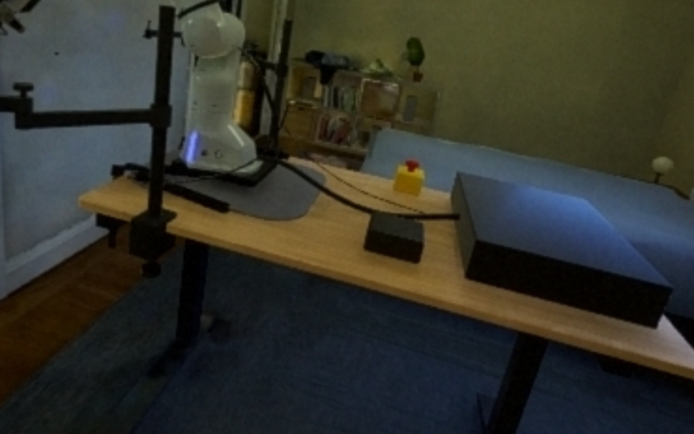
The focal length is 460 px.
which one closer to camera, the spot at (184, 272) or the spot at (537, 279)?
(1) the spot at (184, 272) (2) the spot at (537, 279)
2
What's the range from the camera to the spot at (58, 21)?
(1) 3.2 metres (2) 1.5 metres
2
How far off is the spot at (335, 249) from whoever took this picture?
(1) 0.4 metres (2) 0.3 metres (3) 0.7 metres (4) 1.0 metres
4
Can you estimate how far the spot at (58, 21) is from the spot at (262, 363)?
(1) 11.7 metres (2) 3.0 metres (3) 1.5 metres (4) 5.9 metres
3
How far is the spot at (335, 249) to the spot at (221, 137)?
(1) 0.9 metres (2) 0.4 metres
2
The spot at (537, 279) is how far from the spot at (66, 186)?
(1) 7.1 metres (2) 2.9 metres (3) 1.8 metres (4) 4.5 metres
3
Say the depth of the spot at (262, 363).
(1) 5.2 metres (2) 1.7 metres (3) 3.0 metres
2
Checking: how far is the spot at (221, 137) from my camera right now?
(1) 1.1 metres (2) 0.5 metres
1
